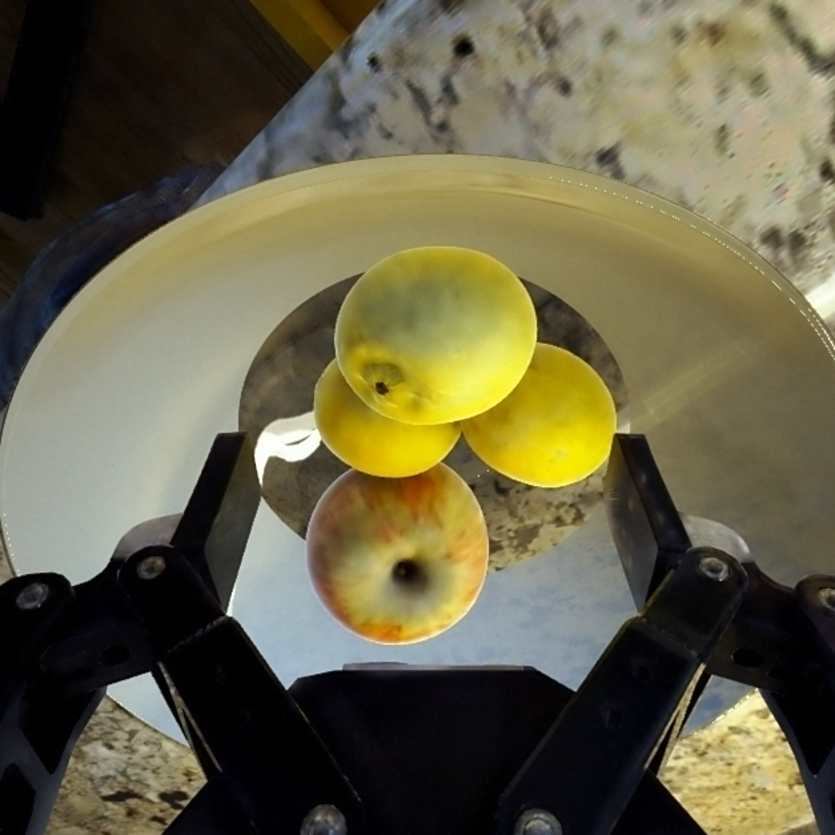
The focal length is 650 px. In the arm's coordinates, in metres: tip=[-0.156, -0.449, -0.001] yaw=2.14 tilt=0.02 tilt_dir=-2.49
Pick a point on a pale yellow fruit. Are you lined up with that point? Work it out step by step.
Pale yellow fruit: pixel (418, 304)
Going straight down, the gripper lands at: (429, 372)
Gap right in the image ≈ -0.003 m
Gap up in the image ≈ 0.017 m
Image right, in the arm's axes = (cos(yaw), sin(yaw)) = (cos(2.14), sin(2.14)) = (-0.539, 0.842)
Image up, in the arm's axes = (-sin(yaw), cos(yaw)) = (-0.842, -0.539)
Move = gap right × image right + gap up × image up = -0.003 × (-0.539, 0.842) + 0.017 × (-0.842, -0.539) = (-0.013, -0.012) m
New position = tip + move = (-0.156, -0.449) + (-0.013, -0.012) = (-0.169, -0.461) m
Length of the move = √((-0.013)² + (-0.012)²) = 0.018 m
Lined up (within 0.02 m)? 0.018 < 0.02, so yes
